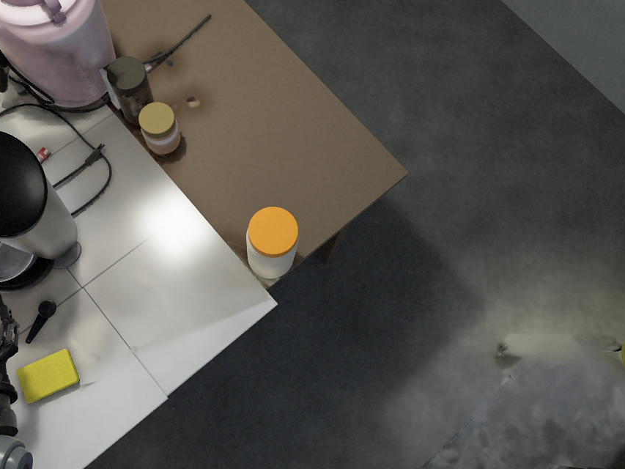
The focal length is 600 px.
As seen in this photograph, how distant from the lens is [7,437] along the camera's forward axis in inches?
36.74

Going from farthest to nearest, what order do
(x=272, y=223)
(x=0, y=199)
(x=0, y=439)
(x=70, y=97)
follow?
(x=70, y=97), (x=272, y=223), (x=0, y=199), (x=0, y=439)

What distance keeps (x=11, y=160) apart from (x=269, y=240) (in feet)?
1.624

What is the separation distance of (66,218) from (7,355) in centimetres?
31.6

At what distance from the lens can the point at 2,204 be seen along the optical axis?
1.036 metres

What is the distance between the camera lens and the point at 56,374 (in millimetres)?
1223

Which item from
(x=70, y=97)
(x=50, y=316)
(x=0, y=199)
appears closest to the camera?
(x=0, y=199)

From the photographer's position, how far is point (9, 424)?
95.0 cm

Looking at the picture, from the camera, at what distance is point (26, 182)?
105.5 centimetres

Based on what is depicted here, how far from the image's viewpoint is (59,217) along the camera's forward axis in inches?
45.95

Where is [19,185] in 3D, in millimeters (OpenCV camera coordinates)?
(-524, -88, 1050)

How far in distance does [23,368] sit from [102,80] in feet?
2.192

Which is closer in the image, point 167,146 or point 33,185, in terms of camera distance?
point 33,185

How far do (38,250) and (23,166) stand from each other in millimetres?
191

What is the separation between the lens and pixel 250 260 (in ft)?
4.212

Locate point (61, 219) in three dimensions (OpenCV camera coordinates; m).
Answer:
(-0.504, -0.030, 1.185)

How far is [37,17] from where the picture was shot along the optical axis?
44.68 inches

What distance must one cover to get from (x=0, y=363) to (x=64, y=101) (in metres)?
0.654

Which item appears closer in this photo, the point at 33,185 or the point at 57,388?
the point at 33,185

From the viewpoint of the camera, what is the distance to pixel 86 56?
4.164 ft

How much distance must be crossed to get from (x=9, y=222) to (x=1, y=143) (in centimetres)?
15.6

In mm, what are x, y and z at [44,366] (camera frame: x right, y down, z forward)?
(-559, 273, 1225)

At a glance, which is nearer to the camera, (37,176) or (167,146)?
(37,176)
